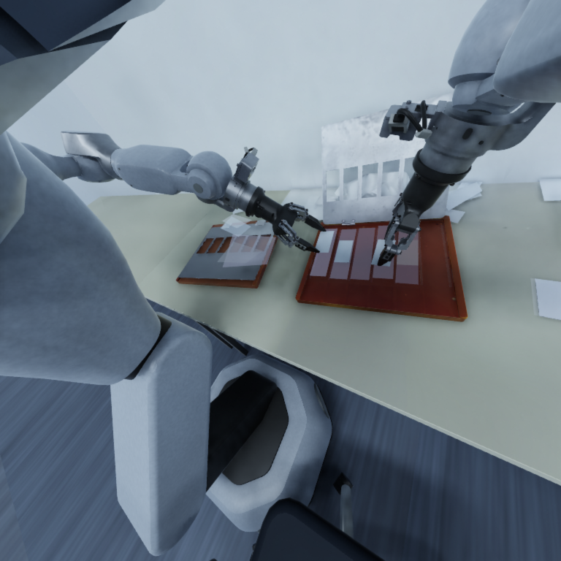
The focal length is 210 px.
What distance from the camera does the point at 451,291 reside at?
388 mm

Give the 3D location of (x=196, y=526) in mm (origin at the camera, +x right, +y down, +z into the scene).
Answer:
(-348, 1013, 870)

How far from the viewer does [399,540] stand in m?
0.69

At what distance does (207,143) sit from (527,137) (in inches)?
37.02

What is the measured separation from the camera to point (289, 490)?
0.65 meters

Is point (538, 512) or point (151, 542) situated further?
point (538, 512)

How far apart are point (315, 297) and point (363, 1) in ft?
1.92

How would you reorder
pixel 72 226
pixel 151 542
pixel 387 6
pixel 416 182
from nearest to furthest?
pixel 72 226
pixel 416 182
pixel 387 6
pixel 151 542

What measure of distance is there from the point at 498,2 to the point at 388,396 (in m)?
0.44

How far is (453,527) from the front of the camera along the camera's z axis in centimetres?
67.5

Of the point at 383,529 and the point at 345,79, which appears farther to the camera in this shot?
the point at 383,529

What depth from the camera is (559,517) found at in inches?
24.77

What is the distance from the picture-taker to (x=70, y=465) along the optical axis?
119.4cm

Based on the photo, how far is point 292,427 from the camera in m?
0.73

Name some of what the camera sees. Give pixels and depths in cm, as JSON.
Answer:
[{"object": "white strip", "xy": [342, 257], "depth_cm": 51.6}, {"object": "slotted board", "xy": [437, 244], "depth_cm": 45.9}, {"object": "translucent film sheet", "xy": [254, 247], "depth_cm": 64.2}]

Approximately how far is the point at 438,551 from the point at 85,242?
1206 millimetres

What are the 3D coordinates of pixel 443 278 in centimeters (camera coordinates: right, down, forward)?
(31.4, -0.4, 40.8)

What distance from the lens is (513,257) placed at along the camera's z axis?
1.326 ft
